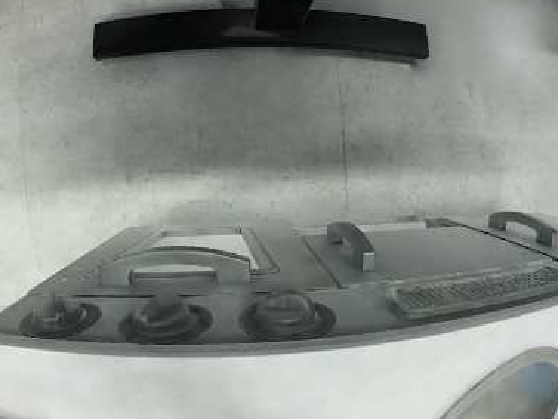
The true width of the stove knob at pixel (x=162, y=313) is twenty-two millimetres.
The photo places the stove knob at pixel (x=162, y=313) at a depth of one hundred ninety-six millimetres.
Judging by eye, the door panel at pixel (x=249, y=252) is three hundred eighty-four millimetres from the camera.
